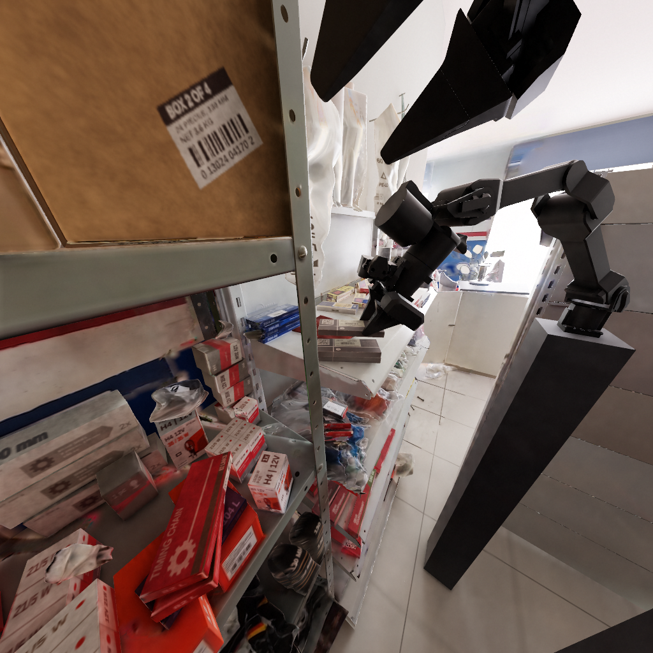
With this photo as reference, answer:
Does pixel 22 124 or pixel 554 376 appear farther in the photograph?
pixel 554 376

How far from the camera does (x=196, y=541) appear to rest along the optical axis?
21.8 cm

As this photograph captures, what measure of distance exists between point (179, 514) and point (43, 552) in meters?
0.182

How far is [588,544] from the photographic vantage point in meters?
1.032

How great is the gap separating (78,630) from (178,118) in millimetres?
458

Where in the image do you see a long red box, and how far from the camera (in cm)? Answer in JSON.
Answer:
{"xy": [191, 556], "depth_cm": 20.7}

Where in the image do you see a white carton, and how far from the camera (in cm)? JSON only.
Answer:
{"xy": [71, 476], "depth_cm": 30.6}

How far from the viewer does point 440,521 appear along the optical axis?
1.062m

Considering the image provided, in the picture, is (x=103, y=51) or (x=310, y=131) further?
(x=310, y=131)

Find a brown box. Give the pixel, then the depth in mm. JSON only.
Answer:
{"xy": [348, 329], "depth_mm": 377}

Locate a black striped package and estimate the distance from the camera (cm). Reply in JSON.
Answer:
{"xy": [293, 560], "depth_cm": 44.6}

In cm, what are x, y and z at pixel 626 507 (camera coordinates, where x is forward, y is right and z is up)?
(88.2, 135.3, -81.5)

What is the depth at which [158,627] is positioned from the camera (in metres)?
0.197

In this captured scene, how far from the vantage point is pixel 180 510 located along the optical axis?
0.249 meters

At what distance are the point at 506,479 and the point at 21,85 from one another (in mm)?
1190

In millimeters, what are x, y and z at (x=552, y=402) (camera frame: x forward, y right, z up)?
(550, 635, -212)

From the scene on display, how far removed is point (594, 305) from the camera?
1.569 feet

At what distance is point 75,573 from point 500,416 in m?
0.975

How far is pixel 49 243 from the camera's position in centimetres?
6.3

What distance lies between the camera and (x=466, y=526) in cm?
86.5

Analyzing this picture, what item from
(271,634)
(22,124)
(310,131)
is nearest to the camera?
(22,124)
